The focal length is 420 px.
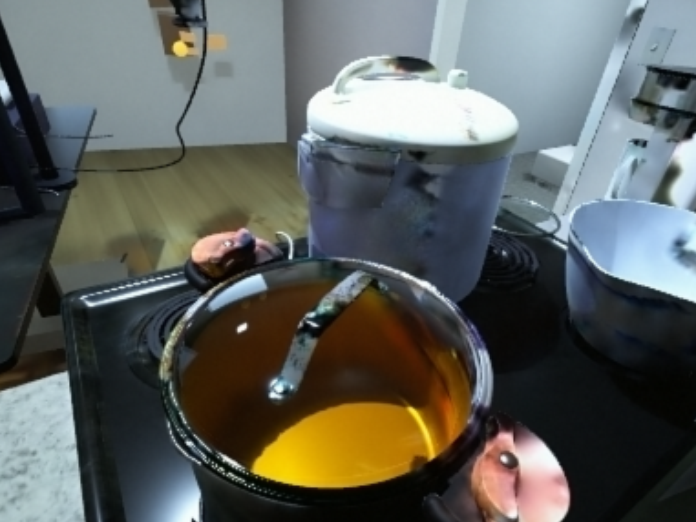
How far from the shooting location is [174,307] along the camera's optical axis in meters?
0.538

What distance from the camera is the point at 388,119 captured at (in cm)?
42.7

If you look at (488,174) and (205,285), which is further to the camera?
(488,174)

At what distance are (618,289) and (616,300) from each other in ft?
0.063

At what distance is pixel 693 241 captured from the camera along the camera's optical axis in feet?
1.789

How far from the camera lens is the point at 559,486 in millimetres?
206

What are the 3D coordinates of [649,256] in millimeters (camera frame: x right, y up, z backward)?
(430, 5, -576)

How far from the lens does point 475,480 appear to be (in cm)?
20.6

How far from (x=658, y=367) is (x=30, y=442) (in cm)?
67.4

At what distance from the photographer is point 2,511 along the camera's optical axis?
37.8 cm

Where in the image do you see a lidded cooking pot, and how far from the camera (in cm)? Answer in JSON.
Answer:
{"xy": [455, 190], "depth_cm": 43.9}

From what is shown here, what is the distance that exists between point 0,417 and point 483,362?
1.640 feet

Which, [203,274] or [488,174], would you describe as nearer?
[203,274]

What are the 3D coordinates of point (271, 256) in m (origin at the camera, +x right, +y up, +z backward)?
(-0.068, 0.002, -0.393)

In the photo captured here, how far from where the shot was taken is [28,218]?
82.3 centimetres

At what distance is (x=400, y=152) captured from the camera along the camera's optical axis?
413 millimetres

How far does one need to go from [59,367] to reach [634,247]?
6.092 feet
